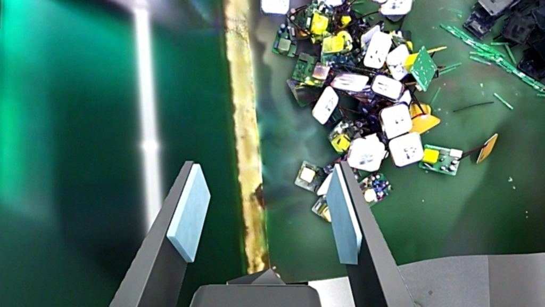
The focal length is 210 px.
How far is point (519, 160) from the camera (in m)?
0.34
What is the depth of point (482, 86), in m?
0.34
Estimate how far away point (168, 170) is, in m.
0.34
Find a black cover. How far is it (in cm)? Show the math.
Location: (473, 21)
Opposite edges: (473, 11), (492, 27)
Size in the image = sqrt((492 - 473)**2 + (27 - 11)**2) = 25 px
Actual size ~ 4.0 cm
Distance = focal length * actual size / size in the image = 210 * 4.0 / 25 = 33.6 cm
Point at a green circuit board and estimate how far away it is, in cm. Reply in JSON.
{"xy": [422, 64], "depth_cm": 27.3}
